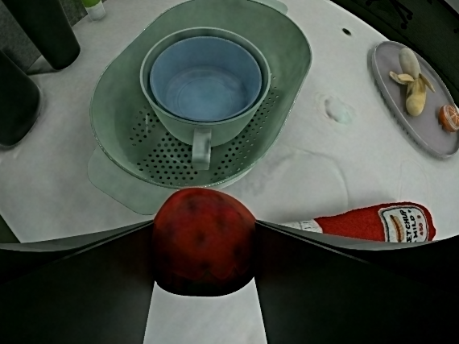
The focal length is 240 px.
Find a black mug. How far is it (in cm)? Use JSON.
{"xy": [9, 100], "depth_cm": 23.2}
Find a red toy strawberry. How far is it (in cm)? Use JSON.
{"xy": [206, 234], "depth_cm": 7.7}
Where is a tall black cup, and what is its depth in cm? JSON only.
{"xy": [44, 22], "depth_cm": 22.8}
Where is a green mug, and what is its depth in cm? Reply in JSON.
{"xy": [198, 134], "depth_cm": 21.0}
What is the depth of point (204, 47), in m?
0.244
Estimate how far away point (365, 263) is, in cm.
2.7
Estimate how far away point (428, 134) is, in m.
0.300
